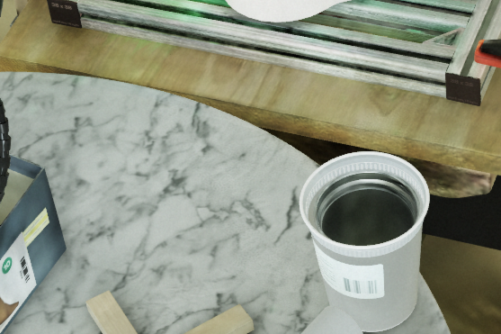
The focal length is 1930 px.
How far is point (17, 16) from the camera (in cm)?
225.9
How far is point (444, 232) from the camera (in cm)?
271.4
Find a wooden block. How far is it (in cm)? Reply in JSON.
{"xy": [106, 313], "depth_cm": 181.3}
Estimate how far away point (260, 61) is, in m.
2.103
